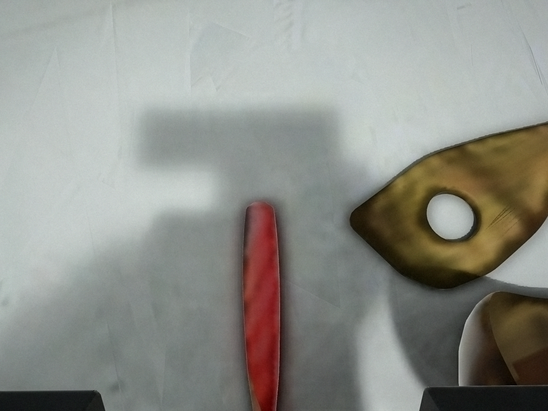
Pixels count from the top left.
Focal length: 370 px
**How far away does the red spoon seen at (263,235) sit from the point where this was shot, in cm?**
I'd say 16.7 centimeters.

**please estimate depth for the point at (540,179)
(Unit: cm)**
Roughly 17.3 centimeters.

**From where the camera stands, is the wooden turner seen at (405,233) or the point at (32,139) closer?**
It's the wooden turner seen at (405,233).

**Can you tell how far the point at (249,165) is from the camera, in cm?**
Depth: 18.7 centimeters.

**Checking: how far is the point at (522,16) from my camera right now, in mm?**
214 millimeters.

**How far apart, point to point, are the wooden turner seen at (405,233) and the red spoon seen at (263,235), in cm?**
Looks like 6.5 centimeters.

